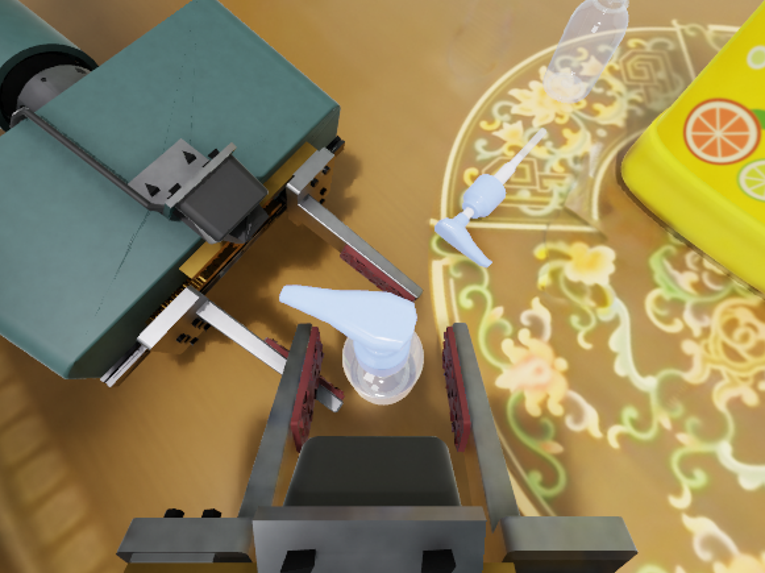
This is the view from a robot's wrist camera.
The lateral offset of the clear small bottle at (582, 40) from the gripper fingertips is 4.8 inches to the right.
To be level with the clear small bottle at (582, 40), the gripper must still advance 6.9 inches.
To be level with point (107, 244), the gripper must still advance 0.6 inches.
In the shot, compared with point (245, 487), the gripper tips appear higher.
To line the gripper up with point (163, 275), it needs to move 3.1 inches to the left.
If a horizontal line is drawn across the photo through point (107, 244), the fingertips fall below it.
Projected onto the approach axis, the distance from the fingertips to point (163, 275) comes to 0.4 inches.
